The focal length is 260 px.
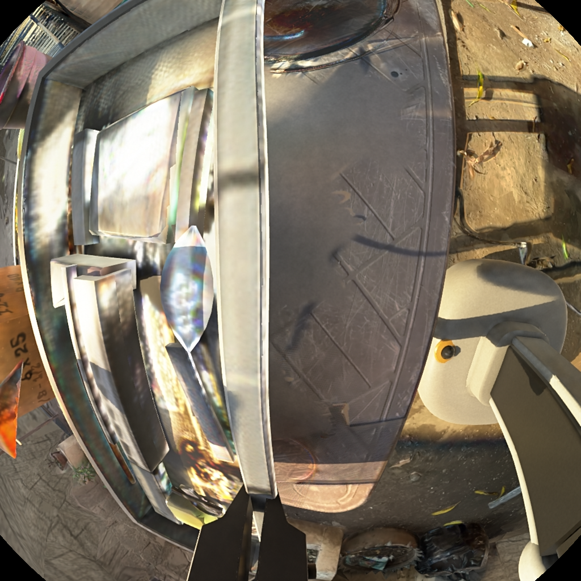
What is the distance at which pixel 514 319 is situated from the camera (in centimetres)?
54.4

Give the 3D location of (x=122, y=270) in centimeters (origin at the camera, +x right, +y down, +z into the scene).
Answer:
(-5.2, -0.6, 6.9)

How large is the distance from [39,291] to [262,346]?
11.1 centimetres

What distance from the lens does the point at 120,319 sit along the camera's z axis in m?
0.068

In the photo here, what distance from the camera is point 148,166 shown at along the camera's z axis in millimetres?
65

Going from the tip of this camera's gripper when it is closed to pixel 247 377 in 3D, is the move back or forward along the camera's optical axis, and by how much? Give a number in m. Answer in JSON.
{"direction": "back", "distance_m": 0.032}

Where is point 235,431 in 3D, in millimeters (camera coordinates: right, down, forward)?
(-15, 38, 62)

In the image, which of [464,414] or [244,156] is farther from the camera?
[464,414]

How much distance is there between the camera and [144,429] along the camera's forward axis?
0.253 feet

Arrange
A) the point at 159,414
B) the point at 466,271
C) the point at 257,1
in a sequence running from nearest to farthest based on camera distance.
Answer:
the point at 257,1 < the point at 159,414 < the point at 466,271

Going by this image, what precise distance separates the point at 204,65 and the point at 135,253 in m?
0.072

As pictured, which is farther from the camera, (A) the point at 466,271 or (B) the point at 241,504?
(A) the point at 466,271

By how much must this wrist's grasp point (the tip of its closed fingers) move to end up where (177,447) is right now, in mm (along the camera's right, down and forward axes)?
(-47, 6, 19)

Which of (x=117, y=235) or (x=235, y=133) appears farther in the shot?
(x=117, y=235)

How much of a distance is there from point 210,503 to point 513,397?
25.65 inches

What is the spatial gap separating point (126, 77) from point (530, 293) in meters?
0.885

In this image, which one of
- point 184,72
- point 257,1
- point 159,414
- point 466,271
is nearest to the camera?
point 257,1

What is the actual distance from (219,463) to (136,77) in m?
0.174

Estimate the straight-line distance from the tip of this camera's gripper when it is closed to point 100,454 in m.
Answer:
0.108

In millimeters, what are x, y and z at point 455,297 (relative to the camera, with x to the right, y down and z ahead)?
(446, 18, 612)

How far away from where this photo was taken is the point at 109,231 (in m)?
0.077

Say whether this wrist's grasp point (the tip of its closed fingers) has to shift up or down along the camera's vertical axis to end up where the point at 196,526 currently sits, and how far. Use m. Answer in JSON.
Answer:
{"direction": "down", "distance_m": 0.076}

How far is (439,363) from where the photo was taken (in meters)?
0.639

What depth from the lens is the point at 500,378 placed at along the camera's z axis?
19.76 inches

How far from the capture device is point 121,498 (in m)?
0.112

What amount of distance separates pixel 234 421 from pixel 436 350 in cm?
71.9

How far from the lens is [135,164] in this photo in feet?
0.219
